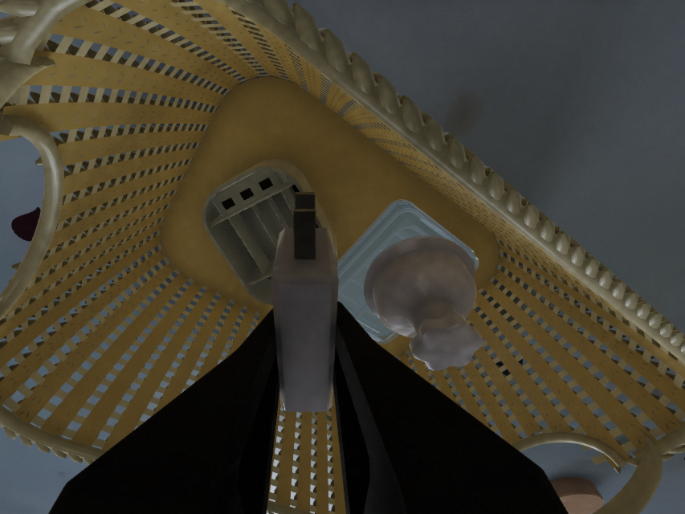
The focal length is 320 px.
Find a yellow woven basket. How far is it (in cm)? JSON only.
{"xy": [242, 126], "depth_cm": 13.4}
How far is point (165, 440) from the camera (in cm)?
4.9
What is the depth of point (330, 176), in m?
0.145
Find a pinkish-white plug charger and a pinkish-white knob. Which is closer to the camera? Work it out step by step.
Pinkish-white plug charger: pixel (309, 344), depth ≈ 9.4 cm
Pinkish-white knob: pixel (434, 290), depth ≈ 13.1 cm
Depths: 9.4 < 13.1
Closer: pinkish-white plug charger
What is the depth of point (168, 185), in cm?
13.8
